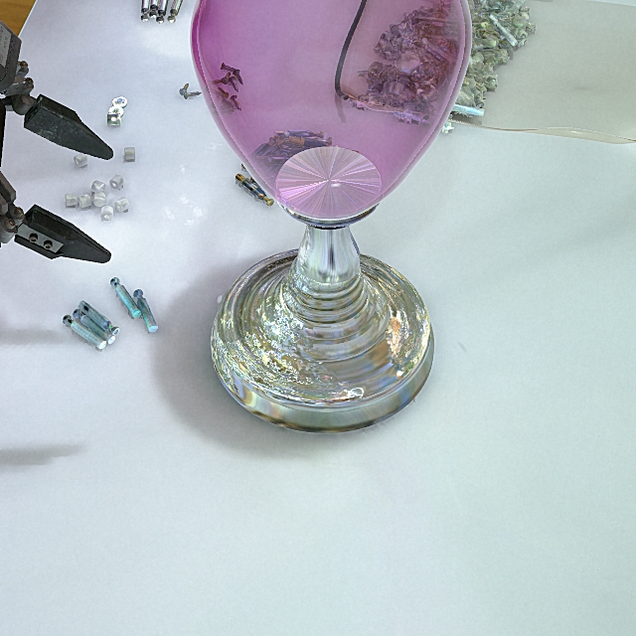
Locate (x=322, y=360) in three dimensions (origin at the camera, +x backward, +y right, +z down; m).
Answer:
(-1.187, 0.003, 0.029)

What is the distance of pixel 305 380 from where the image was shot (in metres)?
1.184

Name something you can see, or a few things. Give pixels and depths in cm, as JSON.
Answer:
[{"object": "metallic bolt", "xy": [148, 319], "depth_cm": 125.1}, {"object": "pink glass vessel", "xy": [289, 328], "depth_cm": 119.1}]

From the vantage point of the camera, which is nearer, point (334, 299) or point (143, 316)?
point (334, 299)

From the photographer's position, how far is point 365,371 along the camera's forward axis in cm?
118.9

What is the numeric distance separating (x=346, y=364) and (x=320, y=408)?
0.118 feet

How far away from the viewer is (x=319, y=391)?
1179mm

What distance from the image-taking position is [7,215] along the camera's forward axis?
3.319 feet

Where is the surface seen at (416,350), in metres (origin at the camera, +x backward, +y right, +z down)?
(-1.208, 0.068, 0.022)

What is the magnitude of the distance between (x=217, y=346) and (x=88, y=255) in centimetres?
18.7

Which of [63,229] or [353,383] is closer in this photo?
[63,229]

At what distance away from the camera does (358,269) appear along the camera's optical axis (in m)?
1.181

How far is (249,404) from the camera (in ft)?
3.929

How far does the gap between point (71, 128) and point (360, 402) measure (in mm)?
267

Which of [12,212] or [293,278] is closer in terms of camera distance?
[12,212]

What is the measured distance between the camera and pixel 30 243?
1.034 m

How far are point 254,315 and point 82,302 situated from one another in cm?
13.3

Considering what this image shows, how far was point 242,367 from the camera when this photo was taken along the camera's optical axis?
1.194 meters
